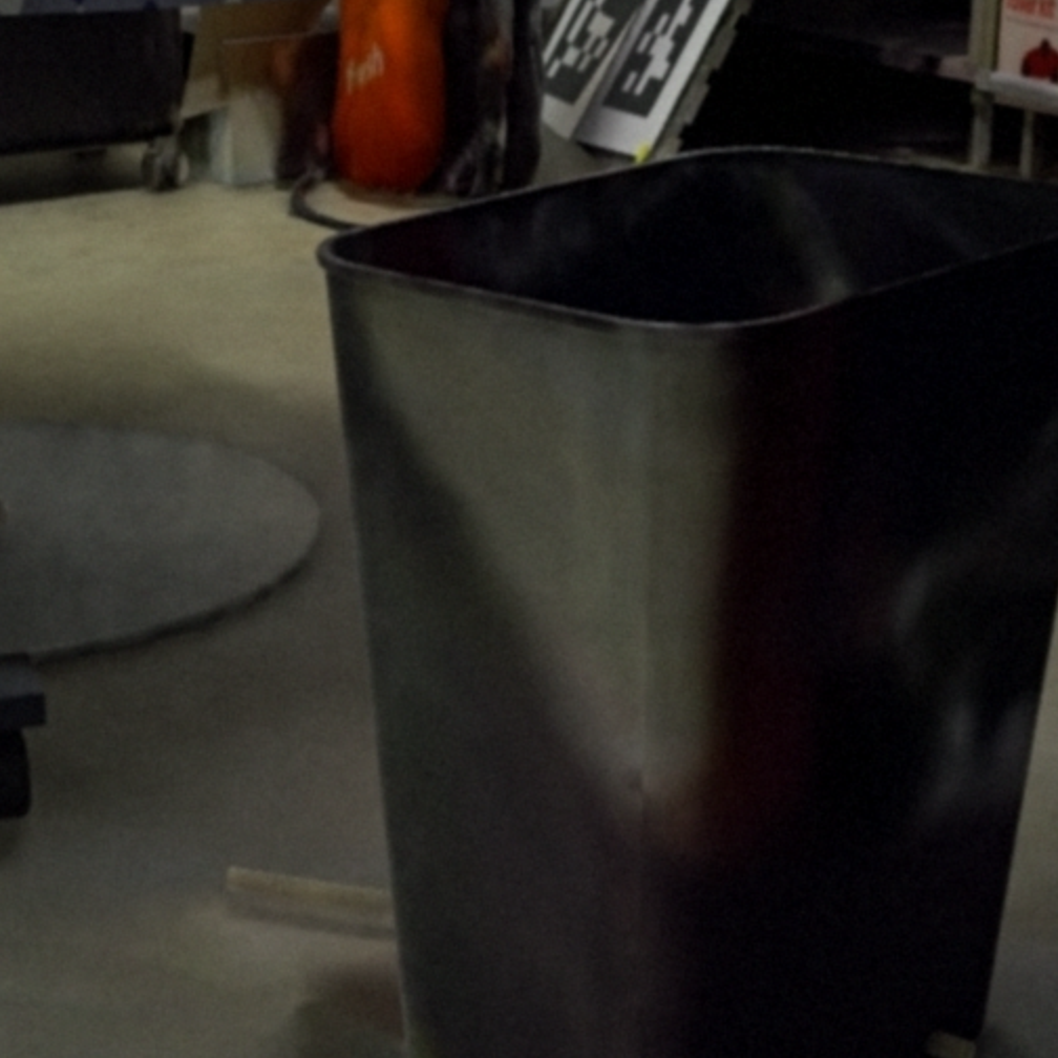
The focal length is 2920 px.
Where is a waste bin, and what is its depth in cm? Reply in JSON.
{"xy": [721, 618], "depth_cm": 116.8}
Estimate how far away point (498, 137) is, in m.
3.129
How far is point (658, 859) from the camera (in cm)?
121.8
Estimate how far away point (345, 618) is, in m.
1.997
